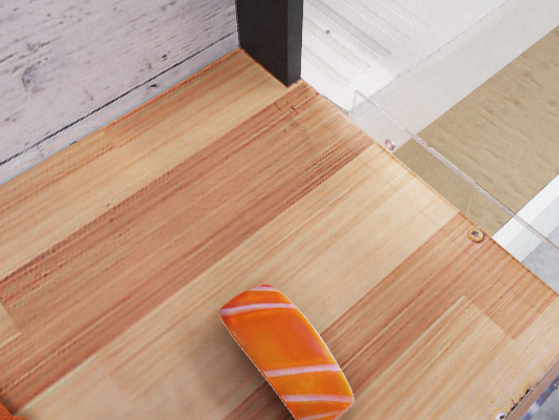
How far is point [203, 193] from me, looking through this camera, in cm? Approximately 29.0 cm.
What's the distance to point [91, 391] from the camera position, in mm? Roughly 238 mm.
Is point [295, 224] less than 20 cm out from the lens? No.
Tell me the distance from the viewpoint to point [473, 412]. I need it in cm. The camera is 23.2 cm from point [473, 412].
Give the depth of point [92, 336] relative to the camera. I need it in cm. 25.1 cm from the camera.
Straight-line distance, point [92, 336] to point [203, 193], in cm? Around 8.9 cm.
